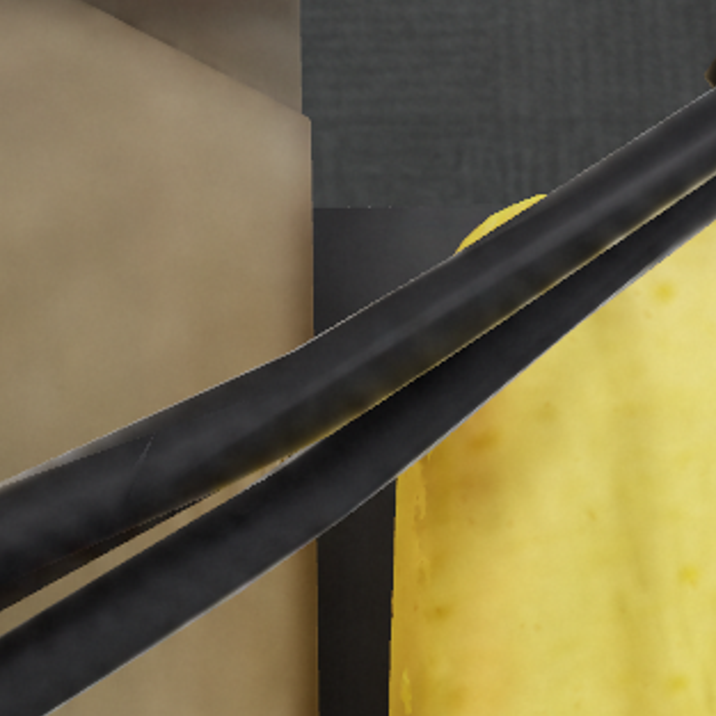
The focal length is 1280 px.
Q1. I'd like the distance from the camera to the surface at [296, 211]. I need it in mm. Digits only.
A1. 203

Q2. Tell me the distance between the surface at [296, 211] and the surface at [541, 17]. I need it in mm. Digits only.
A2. 913

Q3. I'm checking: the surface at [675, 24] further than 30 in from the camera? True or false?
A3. True.

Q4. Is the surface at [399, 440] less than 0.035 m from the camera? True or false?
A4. False.

